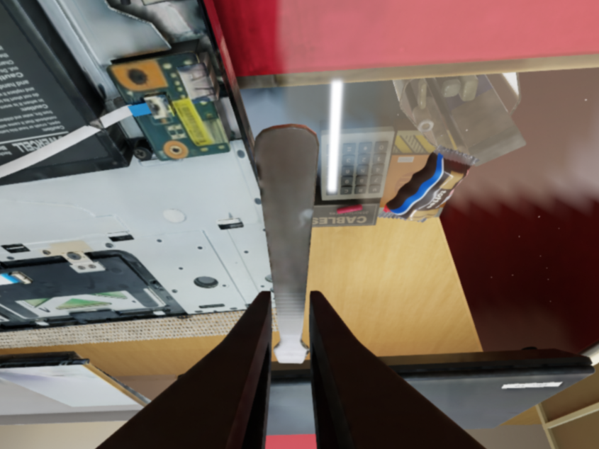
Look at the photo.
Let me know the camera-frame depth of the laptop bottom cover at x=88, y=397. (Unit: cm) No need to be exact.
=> 44 centimetres
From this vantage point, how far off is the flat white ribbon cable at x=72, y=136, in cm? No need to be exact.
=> 12 centimetres
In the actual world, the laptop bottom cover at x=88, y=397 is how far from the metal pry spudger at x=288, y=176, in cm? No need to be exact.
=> 50 centimetres
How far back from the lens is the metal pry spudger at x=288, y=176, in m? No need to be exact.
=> 0.07 metres
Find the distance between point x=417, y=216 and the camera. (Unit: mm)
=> 172 millimetres
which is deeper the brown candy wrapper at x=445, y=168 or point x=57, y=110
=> the brown candy wrapper at x=445, y=168
